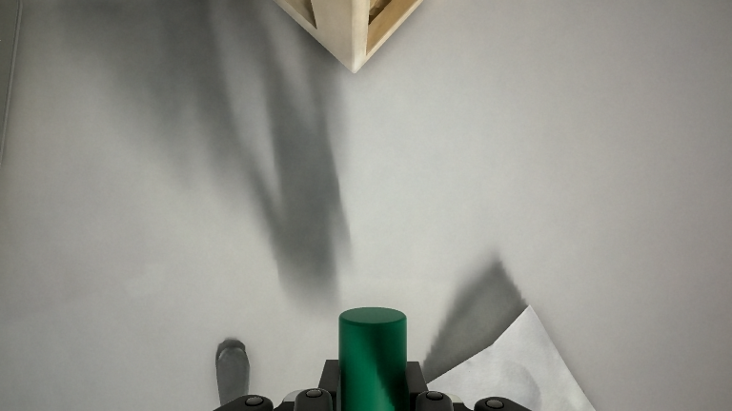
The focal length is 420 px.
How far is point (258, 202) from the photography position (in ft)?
0.757

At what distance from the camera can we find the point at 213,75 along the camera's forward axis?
23.0cm

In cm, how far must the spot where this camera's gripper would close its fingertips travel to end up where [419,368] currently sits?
2.5

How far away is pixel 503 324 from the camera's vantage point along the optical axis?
0.769 ft

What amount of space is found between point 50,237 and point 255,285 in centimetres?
11.5

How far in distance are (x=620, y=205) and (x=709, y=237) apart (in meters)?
0.055

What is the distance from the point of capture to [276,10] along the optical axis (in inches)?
9.06

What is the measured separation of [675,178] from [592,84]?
72 millimetres

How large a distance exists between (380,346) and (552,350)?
11.3 cm

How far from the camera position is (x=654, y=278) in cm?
23.6

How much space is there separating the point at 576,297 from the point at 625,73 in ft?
0.426

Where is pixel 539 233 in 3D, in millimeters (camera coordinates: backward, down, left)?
(-234, 16, -98)

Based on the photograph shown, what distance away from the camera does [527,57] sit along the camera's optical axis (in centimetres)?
23.3

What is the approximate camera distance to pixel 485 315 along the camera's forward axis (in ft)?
0.768

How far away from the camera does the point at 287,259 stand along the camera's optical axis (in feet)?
0.759

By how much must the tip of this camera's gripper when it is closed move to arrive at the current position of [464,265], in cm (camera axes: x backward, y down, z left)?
(-5.2, -4.3, -5.3)

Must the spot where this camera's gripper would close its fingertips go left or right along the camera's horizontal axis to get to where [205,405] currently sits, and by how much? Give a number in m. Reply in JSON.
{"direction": "left", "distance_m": 0.092}

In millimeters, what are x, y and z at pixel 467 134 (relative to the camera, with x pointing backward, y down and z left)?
(-233, -40, -57)

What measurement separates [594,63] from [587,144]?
0.150 ft

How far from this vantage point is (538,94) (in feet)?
0.767

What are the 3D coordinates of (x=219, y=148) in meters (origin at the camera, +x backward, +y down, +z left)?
(-0.230, -0.031, 0.081)

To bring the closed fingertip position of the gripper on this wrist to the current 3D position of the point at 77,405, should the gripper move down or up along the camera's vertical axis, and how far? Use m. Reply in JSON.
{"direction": "down", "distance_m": 0.033}
